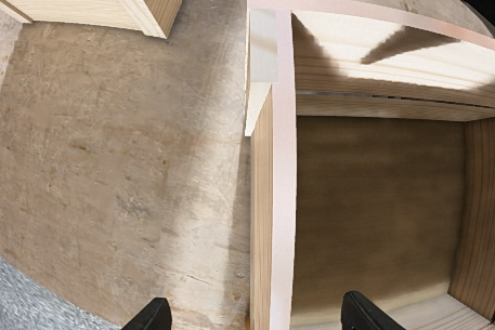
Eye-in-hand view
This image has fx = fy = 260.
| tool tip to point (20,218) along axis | 182 mm |
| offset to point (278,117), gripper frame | right by 4 mm, up by 73 mm, forward by 7 mm |
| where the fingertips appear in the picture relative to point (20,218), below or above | below |
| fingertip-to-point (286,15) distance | 105 mm |
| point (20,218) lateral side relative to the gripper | left |
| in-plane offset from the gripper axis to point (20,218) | left by 359 mm, down by 115 mm |
